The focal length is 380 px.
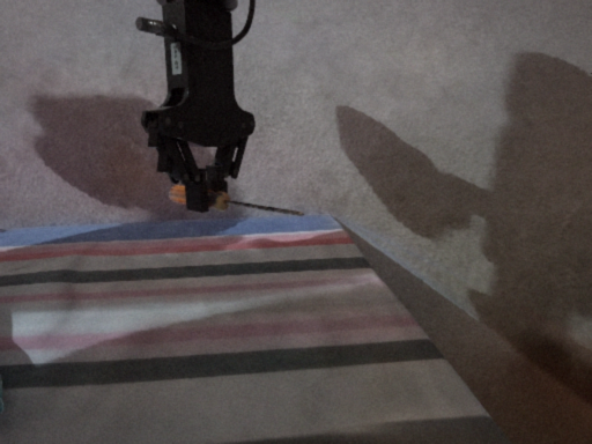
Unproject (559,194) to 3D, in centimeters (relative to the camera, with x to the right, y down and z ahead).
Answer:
(34.6, -3.6, 50.3)

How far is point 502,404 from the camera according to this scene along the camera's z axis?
56.5 centimetres

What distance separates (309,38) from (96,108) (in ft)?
0.859

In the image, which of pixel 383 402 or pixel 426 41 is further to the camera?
pixel 426 41

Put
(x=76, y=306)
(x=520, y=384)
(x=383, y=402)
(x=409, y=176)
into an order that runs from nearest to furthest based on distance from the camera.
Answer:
(x=383, y=402) < (x=76, y=306) < (x=409, y=176) < (x=520, y=384)

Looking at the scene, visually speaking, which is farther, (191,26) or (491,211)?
(491,211)

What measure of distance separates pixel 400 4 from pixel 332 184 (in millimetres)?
222

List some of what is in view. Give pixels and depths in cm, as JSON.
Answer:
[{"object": "orange screwdriver", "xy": [213, 201], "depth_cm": 28.9}]

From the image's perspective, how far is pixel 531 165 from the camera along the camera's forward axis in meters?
0.493

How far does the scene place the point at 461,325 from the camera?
0.535 metres

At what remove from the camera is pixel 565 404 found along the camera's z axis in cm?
57.2

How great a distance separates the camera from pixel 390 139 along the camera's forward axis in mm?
475

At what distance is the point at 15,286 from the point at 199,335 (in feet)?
0.552

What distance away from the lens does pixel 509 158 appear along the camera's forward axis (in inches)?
19.26

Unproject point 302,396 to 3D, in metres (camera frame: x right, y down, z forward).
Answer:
(0.002, 0.065, 0.142)

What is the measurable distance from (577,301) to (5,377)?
641 millimetres

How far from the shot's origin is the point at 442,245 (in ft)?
1.668

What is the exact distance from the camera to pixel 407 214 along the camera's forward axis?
0.497 meters
